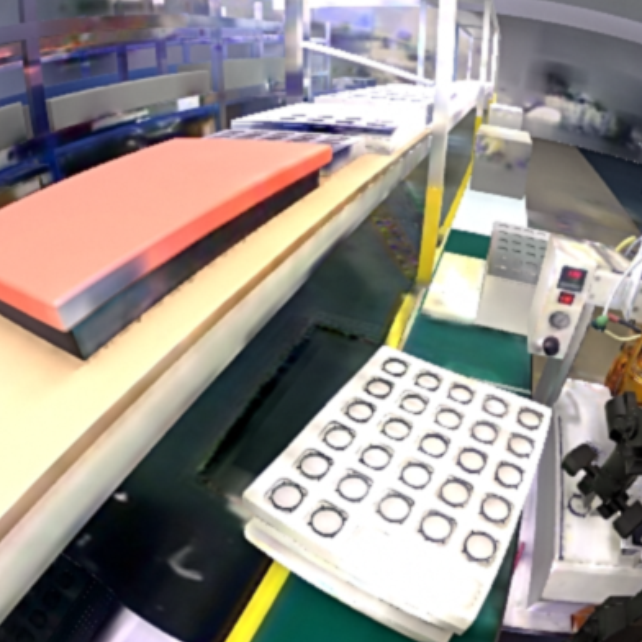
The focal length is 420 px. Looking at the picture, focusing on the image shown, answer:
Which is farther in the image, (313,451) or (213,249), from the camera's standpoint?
(313,451)

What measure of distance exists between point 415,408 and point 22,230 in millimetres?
642

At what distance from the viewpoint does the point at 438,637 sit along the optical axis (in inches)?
17.68

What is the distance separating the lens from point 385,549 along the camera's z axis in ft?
1.66

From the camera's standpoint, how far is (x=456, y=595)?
443 millimetres

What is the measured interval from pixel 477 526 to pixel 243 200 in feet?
1.69

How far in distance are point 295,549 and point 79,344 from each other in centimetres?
46.4

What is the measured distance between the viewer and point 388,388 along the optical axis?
761mm

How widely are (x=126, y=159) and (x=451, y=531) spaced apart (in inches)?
27.15

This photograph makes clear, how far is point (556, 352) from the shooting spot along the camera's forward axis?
728 millimetres

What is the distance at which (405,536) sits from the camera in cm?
51.6

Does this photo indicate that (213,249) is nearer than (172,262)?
No

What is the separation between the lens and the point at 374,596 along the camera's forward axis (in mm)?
508

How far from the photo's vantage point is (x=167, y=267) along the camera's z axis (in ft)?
1.07

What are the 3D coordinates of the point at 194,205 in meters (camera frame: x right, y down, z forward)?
(-0.111, -0.100, 0.348)

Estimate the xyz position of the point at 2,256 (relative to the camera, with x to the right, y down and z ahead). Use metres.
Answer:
(-0.266, -0.051, 0.282)

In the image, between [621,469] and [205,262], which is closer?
[205,262]
